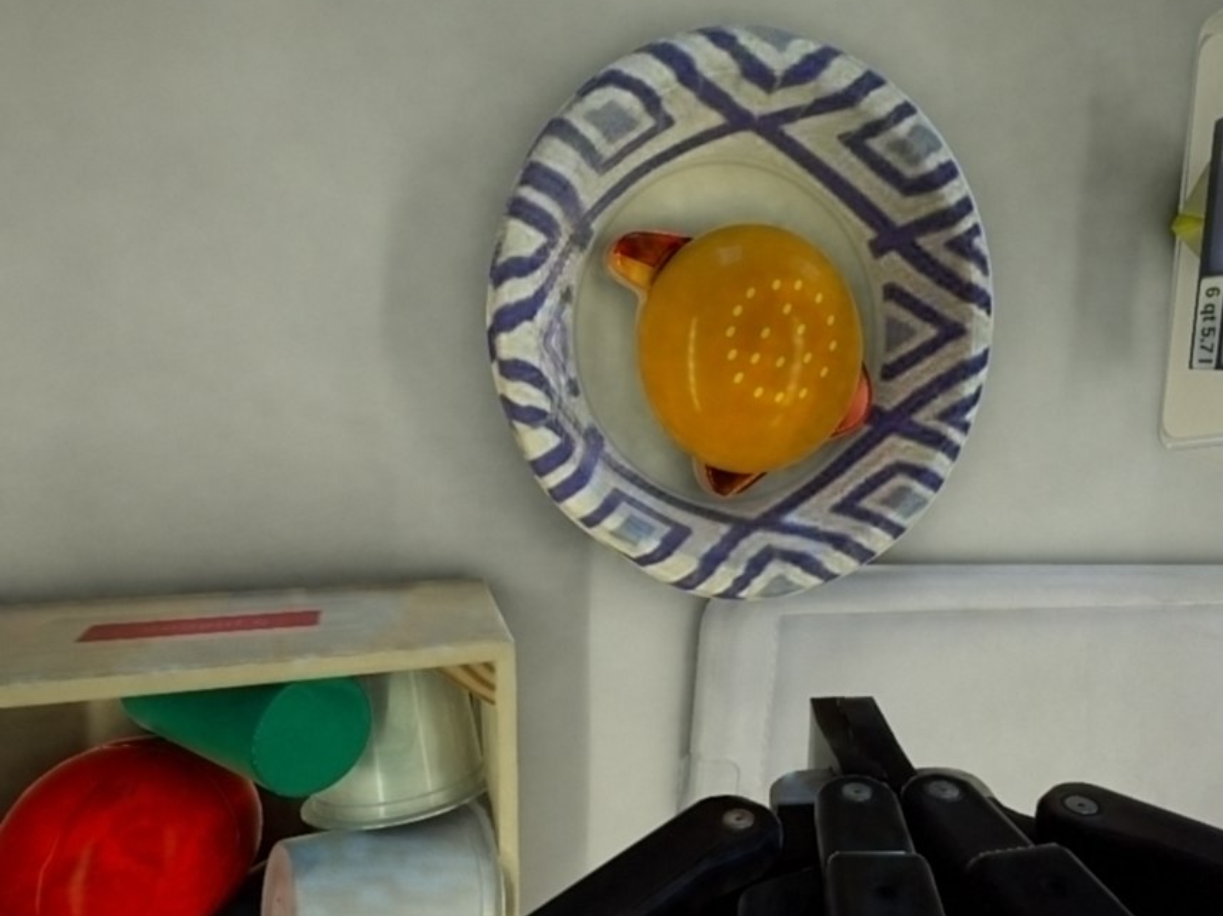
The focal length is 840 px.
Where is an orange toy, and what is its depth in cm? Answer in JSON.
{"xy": [721, 368], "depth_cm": 23.1}
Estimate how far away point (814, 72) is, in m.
0.216
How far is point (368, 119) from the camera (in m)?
0.213
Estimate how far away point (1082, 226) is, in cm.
30.5
